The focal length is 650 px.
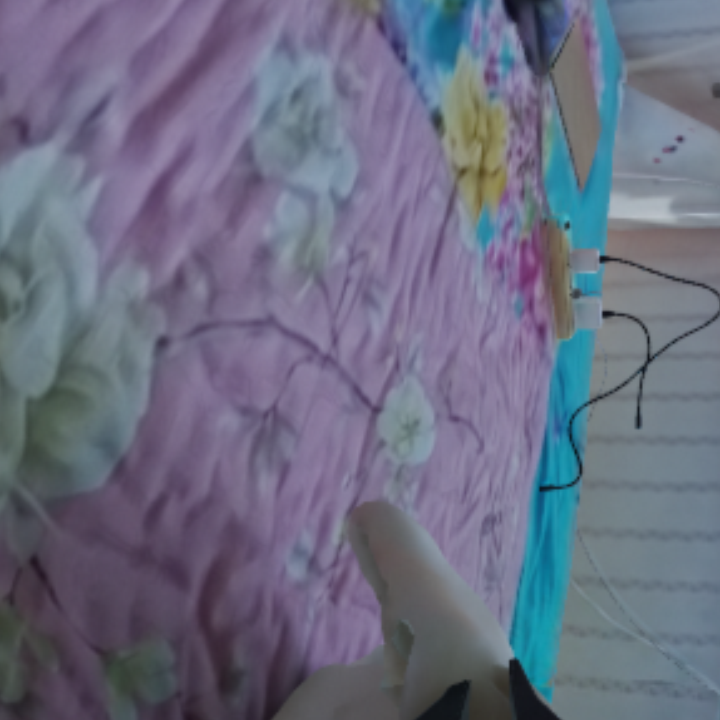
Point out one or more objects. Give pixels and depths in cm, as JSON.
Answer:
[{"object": "power strip", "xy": [563, 222], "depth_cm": 86.7}, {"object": "brown cardboard sheet", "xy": [570, 86], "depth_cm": 96.9}]

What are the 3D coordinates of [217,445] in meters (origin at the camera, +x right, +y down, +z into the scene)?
(-0.079, 0.046, 0.347)

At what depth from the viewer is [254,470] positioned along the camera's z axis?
0.369 metres

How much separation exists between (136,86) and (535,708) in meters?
0.303

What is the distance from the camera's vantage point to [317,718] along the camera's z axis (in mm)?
333

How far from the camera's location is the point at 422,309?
543 millimetres

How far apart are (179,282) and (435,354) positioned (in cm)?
29.2

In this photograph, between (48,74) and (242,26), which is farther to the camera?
(242,26)

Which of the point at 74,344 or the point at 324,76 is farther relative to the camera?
the point at 324,76

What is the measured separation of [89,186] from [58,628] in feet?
0.625

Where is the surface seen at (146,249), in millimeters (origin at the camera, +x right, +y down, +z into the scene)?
(-108, -53, 310)

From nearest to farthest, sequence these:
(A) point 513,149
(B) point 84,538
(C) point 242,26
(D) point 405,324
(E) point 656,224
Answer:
(B) point 84,538 → (C) point 242,26 → (D) point 405,324 → (A) point 513,149 → (E) point 656,224

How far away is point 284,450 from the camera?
0.386m

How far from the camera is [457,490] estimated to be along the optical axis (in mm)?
607

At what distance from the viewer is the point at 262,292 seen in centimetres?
36.2

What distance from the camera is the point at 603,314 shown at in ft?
2.962

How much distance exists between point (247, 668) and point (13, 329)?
222mm

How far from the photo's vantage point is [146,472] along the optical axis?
0.997ft
